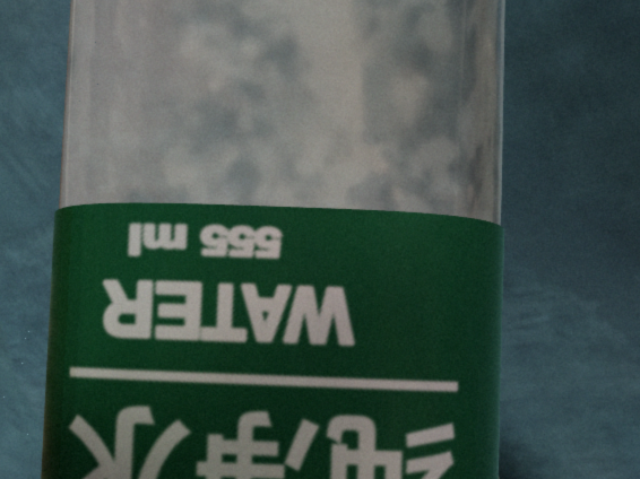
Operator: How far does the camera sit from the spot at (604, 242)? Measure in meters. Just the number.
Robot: 0.244
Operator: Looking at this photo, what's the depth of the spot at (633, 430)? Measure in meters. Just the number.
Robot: 0.280
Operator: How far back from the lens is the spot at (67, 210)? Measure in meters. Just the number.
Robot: 0.123
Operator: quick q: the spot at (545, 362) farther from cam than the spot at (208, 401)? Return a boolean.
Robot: true
